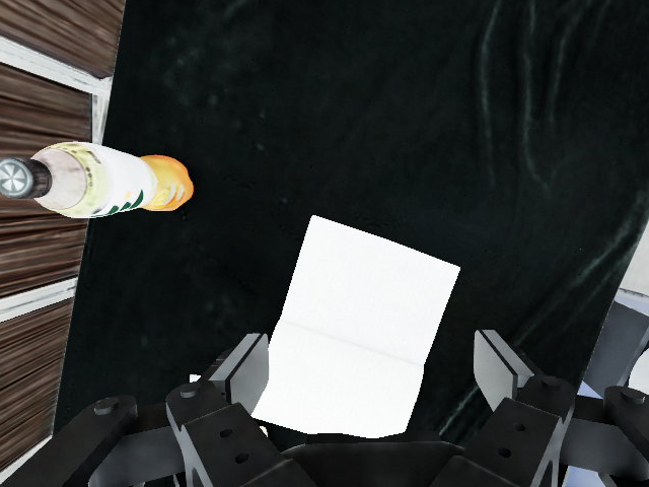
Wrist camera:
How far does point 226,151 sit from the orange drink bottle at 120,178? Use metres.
0.148 metres

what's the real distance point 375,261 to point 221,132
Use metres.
0.260 metres

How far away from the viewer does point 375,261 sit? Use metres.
0.453 metres

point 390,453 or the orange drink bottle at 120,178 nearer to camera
point 390,453

